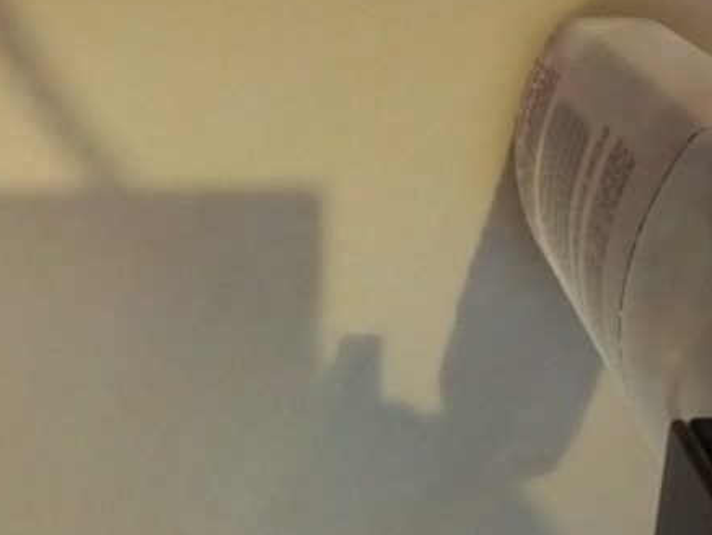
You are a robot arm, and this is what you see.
From the white container at (603, 160) to pixel (558, 340) it is 7.4 centimeters.
Of pixel (30, 80) and the white container at (603, 160), the more distant from the viewpoint is pixel (30, 80).
The camera sees pixel (660, 374) at a depth of 14.2 centimeters.
Pixel (618, 501) sits 25.9 centimeters from the camera.
The depth at pixel (196, 530) is 25.5 centimeters.
Measured point to point, pixel (30, 80) and pixel (119, 449) are 7.6 centimeters apart.
Pixel (558, 340) lies at roughly 24.3 centimeters from the camera.
